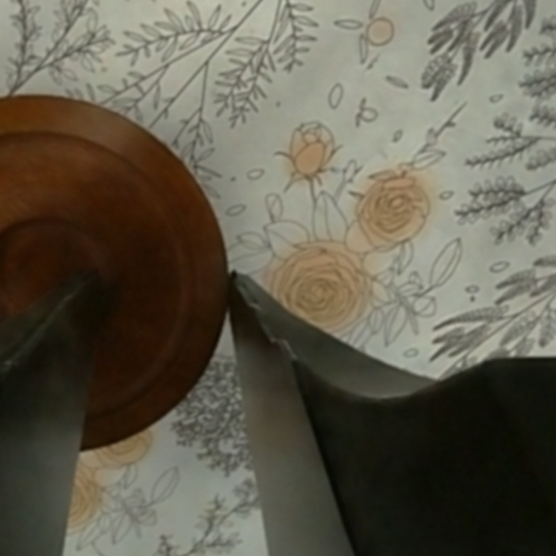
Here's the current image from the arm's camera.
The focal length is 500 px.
Question: which is nearer, pixel x=228, y=98 or pixel x=431, y=276
Format: JSON
Answer: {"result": "pixel x=228, y=98"}

Question: Pixel x=127, y=491 vs pixel x=319, y=553, which is nearer the lens? Format: JSON
Answer: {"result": "pixel x=319, y=553"}

Question: What distance is pixel x=72, y=17 from the camera at, in centimetres? Format: JSON
Answer: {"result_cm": 15.6}

Question: Camera-to-pixel x=245, y=305 range, in centimetres? Format: JSON
Answer: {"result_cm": 12.3}

Question: Tell me the distance between the camera and pixel x=329, y=318. Report lengths in centimetres. Format: JSON
Answer: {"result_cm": 21.4}

